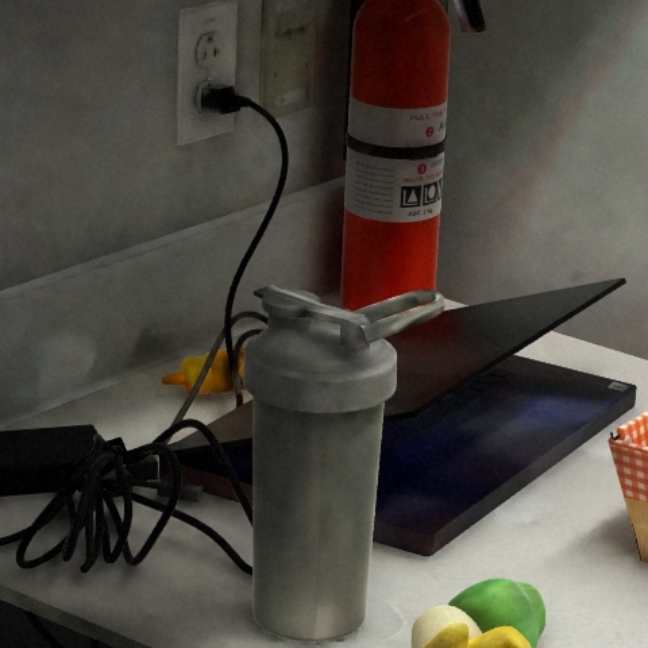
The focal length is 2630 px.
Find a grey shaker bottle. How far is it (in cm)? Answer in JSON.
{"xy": [332, 492], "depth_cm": 168.5}
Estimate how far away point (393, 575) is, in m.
1.83
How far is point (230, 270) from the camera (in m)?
2.22
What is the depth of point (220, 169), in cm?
220.6
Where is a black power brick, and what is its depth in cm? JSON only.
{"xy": [95, 462], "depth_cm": 181.7}
